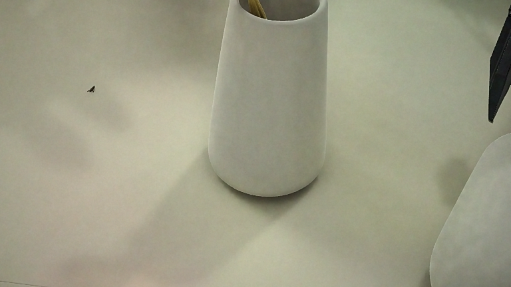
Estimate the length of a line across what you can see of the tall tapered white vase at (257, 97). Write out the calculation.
Real size ~ 7.2 cm
Edges: (213, 97), (326, 98)
Size in pixels = sqrt((326 - 213)**2 + (98 - 97)**2) = 113 px
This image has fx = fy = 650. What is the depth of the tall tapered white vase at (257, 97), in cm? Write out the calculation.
Depth = focal length * real size / size in pixels = 650 * 7.2 / 113 = 41.4 cm
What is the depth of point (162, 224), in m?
0.426
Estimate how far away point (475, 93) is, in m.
0.537
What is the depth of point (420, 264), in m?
0.414
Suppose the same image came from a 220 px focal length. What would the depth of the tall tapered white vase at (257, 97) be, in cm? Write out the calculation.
Depth = focal length * real size / size in pixels = 220 * 7.2 / 113 = 14.0 cm
